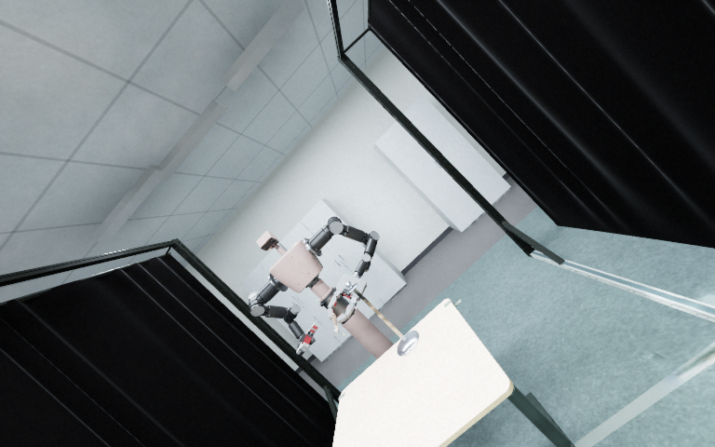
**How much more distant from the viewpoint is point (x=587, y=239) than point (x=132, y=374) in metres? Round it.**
about 0.3m

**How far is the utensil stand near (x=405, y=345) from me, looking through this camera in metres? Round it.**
about 1.2m

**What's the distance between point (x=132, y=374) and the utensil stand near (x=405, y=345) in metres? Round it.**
about 1.6m

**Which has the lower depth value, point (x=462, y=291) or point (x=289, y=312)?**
point (x=289, y=312)

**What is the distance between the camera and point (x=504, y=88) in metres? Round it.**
about 1.4m

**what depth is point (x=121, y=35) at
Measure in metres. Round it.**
about 1.2m

